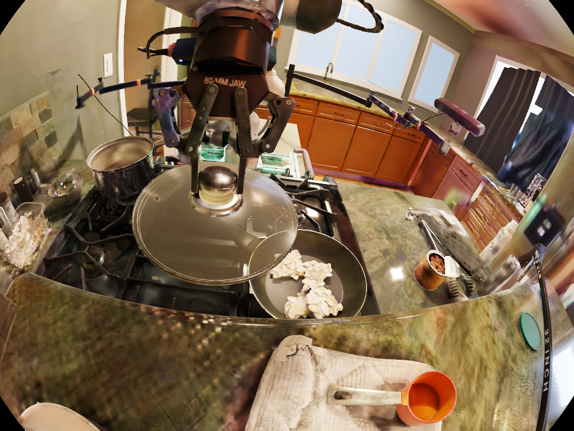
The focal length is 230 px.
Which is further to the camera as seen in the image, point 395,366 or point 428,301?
point 428,301

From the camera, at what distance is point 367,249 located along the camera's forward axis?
580mm

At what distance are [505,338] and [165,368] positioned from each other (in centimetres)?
49.2

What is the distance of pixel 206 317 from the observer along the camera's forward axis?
0.216 m

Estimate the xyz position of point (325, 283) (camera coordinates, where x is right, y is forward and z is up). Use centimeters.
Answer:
(6.9, 40.5, -12.2)

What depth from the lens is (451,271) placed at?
0.469m

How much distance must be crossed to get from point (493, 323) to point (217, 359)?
419 mm

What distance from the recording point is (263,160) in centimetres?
109.2

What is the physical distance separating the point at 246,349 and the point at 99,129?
4.085 ft

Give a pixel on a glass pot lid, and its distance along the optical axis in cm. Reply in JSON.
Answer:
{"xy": [216, 228], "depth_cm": 21.6}

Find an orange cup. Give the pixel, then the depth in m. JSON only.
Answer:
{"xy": [438, 399], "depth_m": 0.150}

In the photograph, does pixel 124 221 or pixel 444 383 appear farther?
pixel 124 221

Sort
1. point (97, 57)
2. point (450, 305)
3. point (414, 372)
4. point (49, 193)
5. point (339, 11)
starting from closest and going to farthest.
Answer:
point (414, 372) < point (339, 11) < point (450, 305) < point (49, 193) < point (97, 57)

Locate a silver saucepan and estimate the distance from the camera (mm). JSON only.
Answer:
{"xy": [128, 160], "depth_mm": 549}

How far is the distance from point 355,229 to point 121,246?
1.956 feet

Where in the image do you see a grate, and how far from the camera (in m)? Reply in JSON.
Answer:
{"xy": [87, 216], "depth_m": 0.433}

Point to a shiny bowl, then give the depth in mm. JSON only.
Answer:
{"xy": [61, 187], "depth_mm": 477}

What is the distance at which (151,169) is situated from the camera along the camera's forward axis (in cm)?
50.4

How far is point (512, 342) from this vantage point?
223 mm

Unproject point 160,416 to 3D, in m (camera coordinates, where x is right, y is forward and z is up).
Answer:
(-0.110, 0.127, -0.173)

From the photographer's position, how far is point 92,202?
1.544ft

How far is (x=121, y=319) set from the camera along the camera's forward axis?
18.3 cm
